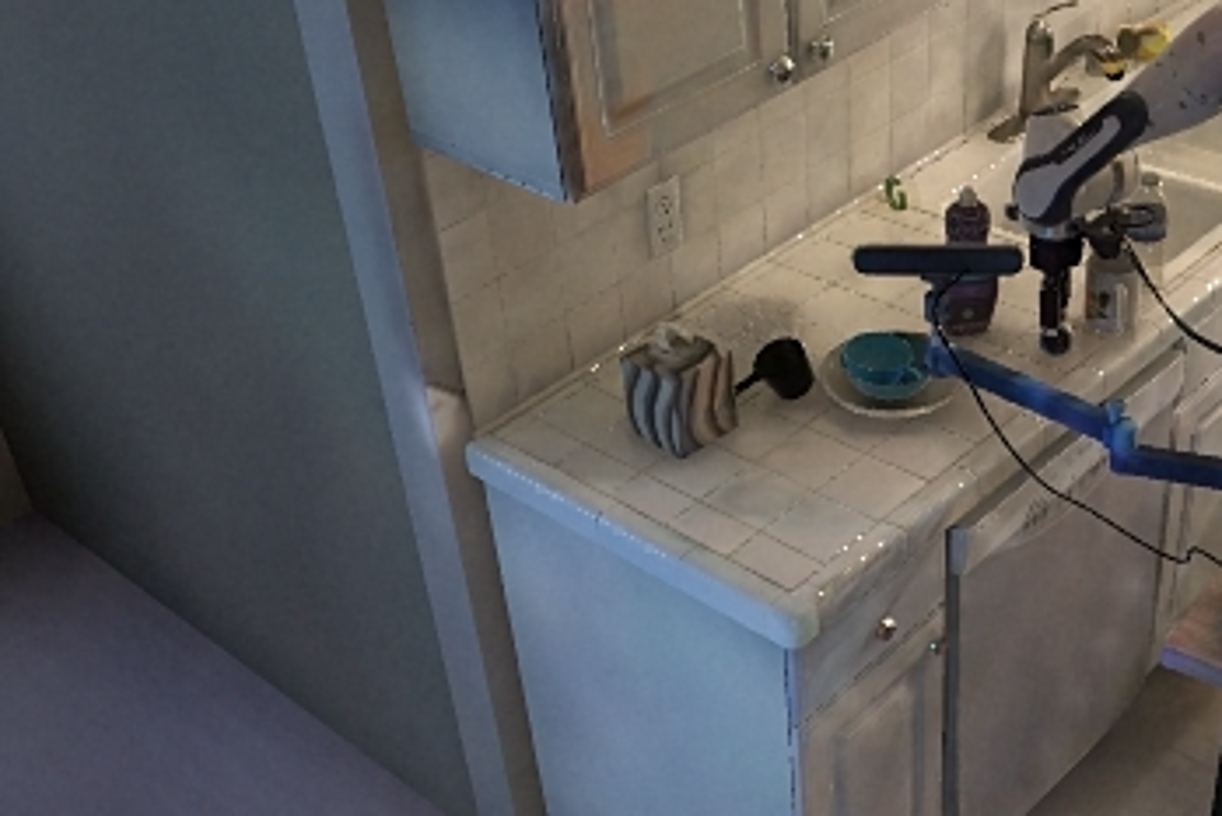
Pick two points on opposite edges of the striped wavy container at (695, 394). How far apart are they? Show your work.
Physical span: about 15.4 cm
Edge pixels: (627, 404), (734, 390)
Span in pixels = sqrt((734 - 627)^2 + (404 - 390)^2) = 108 px
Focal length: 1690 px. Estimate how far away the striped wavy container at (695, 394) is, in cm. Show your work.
Depth = focal length * physical span / span in pixels = 1690 * 15.4 / 108 = 241.0 cm
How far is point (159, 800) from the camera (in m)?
3.230
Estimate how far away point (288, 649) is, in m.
3.289
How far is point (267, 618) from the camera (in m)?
3.283
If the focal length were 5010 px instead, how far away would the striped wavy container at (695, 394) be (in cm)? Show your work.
Depth = focal length * physical span / span in pixels = 5010 * 15.4 / 108 = 714.4 cm
